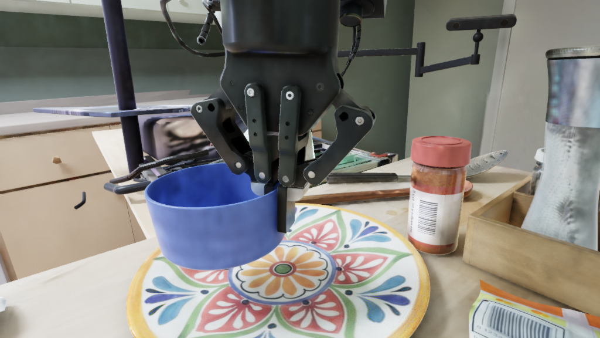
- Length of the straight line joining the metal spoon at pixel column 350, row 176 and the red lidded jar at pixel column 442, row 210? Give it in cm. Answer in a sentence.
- I get 23.9 centimetres.
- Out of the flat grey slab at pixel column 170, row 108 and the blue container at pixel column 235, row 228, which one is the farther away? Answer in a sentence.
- The flat grey slab is the farther one.
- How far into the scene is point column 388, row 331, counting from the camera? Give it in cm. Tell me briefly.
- 21.7 centimetres or so.
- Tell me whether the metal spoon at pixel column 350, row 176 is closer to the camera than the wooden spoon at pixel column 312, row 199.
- No
